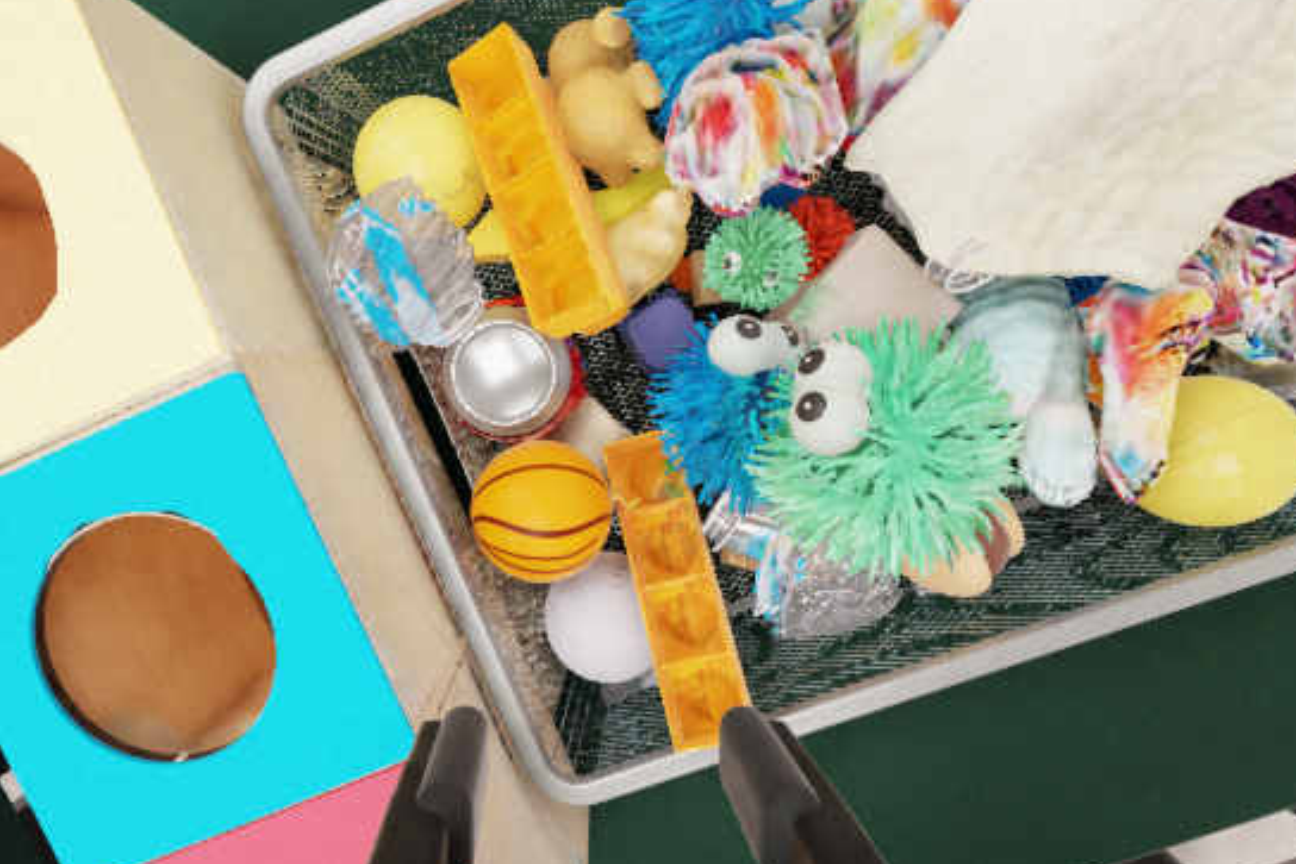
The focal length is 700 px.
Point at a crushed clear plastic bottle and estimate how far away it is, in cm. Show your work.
Pixel: (396, 255)
Edges: (345, 211), (464, 330)
Size in the image = sqrt((464 - 345)^2 + (330 - 211)^2) = 168 px
True size: about 6.8 cm
Distance = focal length * true size / size in the image = 700 * 6.8 / 168 = 28.3 cm
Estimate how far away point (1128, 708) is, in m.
0.35
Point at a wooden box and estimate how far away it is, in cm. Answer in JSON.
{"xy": [117, 691], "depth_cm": 26.6}
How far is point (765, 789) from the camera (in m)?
0.11
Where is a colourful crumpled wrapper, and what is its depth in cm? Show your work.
Pixel: (784, 105)
Edges: (665, 148), (840, 104)
Size in the image = sqrt((840 - 665)^2 + (148 - 104)^2) = 180 px
True size: about 6.4 cm
Distance = focal length * true size / size in the image = 700 * 6.4 / 180 = 24.9 cm
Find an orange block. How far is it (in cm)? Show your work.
Pixel: (553, 267)
Edges: (488, 35), (588, 335)
Size in the image = sqrt((588 - 488)^2 + (335 - 35)^2) = 316 px
True size: about 13.1 cm
Distance = focal length * true size / size in the image = 700 * 13.1 / 316 = 29.0 cm
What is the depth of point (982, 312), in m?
0.29
